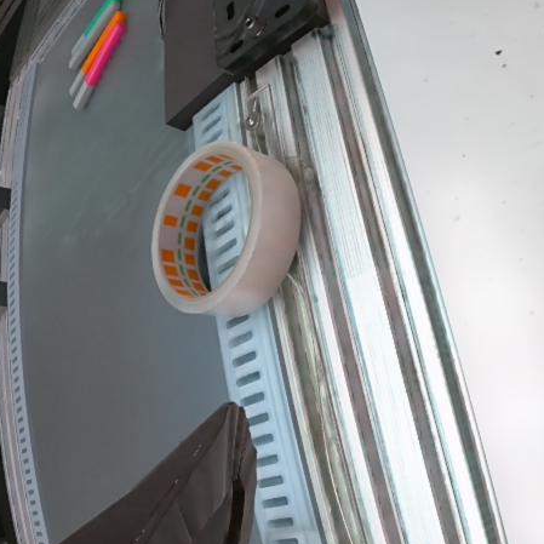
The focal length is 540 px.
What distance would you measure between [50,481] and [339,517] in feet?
1.177

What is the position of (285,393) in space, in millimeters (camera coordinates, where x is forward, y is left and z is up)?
(263, -6, -59)

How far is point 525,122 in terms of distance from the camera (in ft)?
0.641

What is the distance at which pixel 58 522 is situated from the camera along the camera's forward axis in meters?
0.465

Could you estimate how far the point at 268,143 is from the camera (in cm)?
30.6

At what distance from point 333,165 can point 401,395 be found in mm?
119

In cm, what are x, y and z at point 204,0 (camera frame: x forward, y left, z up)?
(36.4, 5.9, 19.7)

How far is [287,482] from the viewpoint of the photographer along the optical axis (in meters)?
0.255

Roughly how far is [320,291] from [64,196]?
0.356m

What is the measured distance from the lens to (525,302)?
185mm

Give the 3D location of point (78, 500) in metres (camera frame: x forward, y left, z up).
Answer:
(0.433, 0.182, -0.192)

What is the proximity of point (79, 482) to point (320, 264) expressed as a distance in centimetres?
31.6

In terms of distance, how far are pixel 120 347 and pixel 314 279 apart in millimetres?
193

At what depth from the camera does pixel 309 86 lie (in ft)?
0.956

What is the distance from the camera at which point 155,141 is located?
0.401 m

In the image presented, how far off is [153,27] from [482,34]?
1.080ft

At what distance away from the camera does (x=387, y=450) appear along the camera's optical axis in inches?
8.74

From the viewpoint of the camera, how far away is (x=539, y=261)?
7.21 inches
